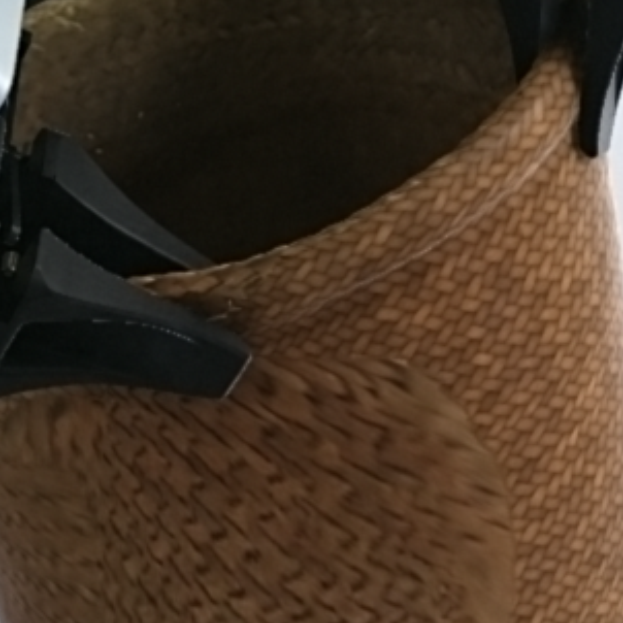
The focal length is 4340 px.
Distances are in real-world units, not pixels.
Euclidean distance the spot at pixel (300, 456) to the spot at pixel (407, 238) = 0.08 m
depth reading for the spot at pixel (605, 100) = 1.24 m
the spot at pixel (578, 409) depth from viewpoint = 1.27 m
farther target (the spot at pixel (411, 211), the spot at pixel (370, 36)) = The spot at pixel (370, 36)
